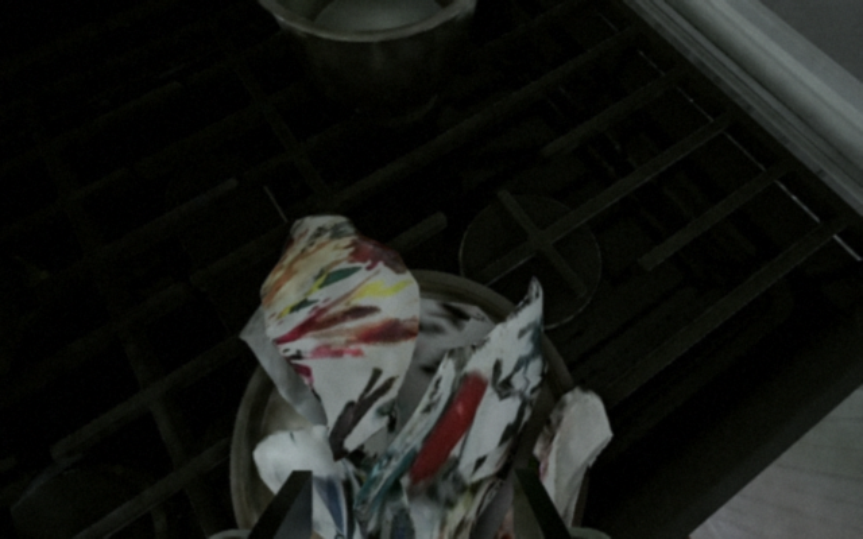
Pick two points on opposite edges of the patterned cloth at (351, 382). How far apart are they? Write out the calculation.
Physical span ≈ 14.9 cm
Endpoints: (253, 351), (521, 436)
Apparent span = √((521 - 253)² + (436 - 351)²) = 281 px
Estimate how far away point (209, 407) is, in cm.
29.6
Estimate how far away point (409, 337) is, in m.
0.145
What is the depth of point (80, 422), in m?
0.294
